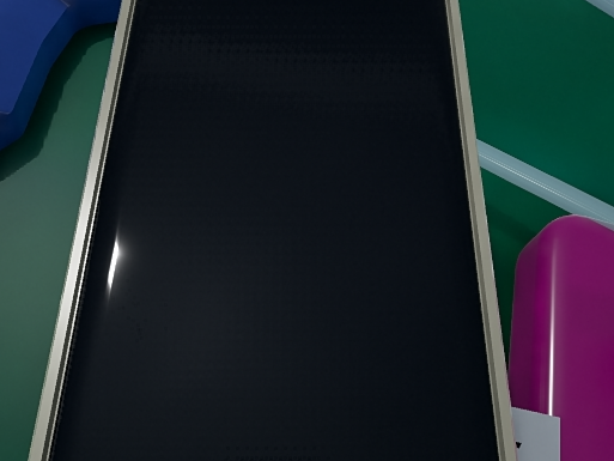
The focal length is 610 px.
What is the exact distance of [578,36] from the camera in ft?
0.80

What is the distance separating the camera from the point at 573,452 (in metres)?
0.15

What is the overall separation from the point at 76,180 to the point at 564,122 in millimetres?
174

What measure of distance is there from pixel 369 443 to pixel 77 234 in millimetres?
61

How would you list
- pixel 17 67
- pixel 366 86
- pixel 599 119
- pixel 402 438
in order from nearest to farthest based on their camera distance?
pixel 402 438, pixel 366 86, pixel 17 67, pixel 599 119

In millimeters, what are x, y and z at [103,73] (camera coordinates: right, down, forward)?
(-72, -55, 213)

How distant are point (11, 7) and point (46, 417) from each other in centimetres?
15.4

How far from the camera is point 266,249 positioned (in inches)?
4.20

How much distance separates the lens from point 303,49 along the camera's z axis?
12.7 centimetres

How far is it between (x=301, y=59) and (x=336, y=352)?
0.203 ft

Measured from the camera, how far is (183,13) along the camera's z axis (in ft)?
0.43

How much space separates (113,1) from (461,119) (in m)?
0.15

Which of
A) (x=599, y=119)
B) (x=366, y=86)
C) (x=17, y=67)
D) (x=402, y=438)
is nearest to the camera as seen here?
(x=402, y=438)

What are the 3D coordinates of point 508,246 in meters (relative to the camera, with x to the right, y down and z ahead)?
(0.066, 0.005, 0.199)

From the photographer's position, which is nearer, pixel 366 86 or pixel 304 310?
pixel 304 310

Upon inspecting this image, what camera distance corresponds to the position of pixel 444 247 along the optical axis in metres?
0.11

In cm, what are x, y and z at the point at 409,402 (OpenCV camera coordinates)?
(1.6, 2.7, 9.6)

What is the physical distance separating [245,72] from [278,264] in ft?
0.14

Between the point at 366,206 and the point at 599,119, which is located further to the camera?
the point at 599,119

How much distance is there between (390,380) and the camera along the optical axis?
0.10 meters

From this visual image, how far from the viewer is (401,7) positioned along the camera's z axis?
0.439ft

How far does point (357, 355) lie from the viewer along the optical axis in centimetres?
9.9

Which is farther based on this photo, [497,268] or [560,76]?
[560,76]
